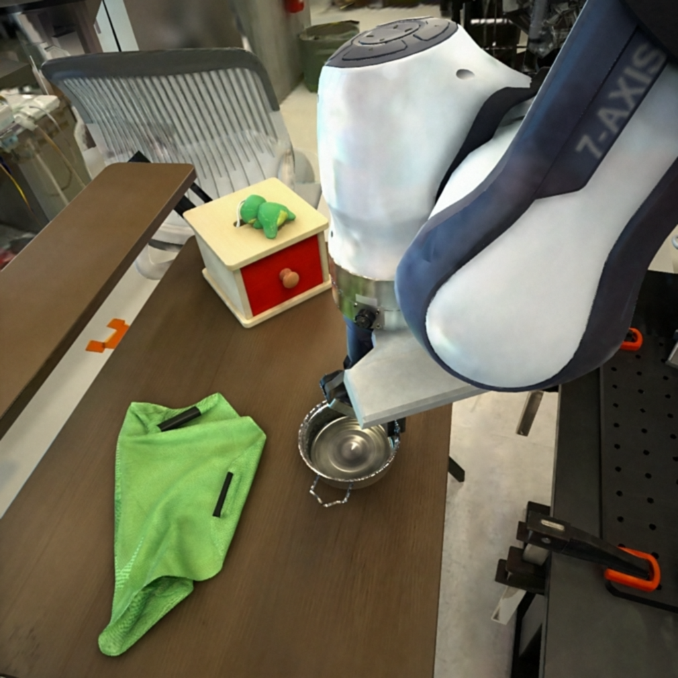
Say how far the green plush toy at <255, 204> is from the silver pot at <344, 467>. 34.9 cm
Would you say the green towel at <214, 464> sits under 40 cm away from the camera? no
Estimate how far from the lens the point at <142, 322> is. 72.8 cm
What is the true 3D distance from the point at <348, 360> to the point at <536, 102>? 29.1 cm
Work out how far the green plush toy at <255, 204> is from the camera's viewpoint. 65.6 cm
